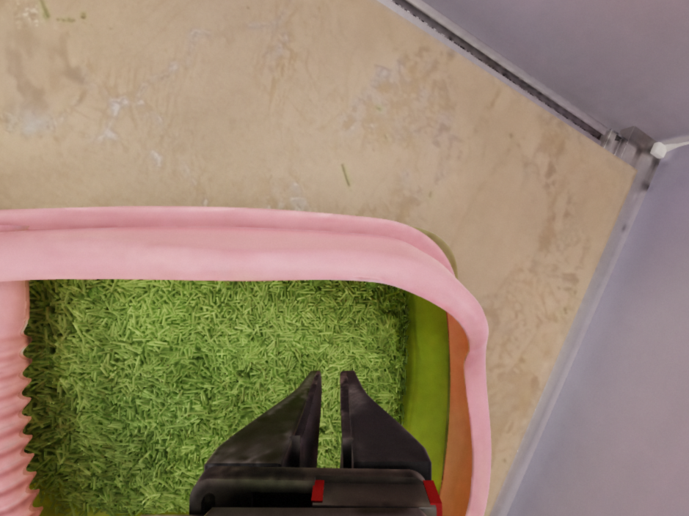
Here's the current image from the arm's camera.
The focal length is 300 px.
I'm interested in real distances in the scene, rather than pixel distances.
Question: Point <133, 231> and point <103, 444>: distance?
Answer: 20.6 cm

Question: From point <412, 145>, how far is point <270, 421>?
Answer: 27.1 cm

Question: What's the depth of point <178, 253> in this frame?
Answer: 13.5 cm

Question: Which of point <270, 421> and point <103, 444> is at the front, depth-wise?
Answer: Point <270, 421>

